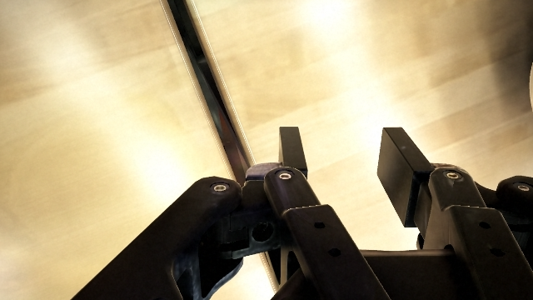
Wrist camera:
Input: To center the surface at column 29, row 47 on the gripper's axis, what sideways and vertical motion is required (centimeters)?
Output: Left: 15.2 centimeters, then up: 2.2 centimeters
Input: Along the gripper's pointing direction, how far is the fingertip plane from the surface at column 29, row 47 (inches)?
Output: 3.3 inches
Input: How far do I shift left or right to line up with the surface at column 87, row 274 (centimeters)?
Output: Left: 15.1 centimeters
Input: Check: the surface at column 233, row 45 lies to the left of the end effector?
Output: Yes
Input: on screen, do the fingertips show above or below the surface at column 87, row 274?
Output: Above
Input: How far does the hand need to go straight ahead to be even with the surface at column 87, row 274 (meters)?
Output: 0.086 meters
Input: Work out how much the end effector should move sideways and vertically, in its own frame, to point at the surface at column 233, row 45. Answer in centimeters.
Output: Left: 4.5 centimeters, then up: 1.6 centimeters
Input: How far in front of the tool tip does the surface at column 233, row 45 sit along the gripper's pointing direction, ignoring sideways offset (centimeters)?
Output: 11.2 centimeters
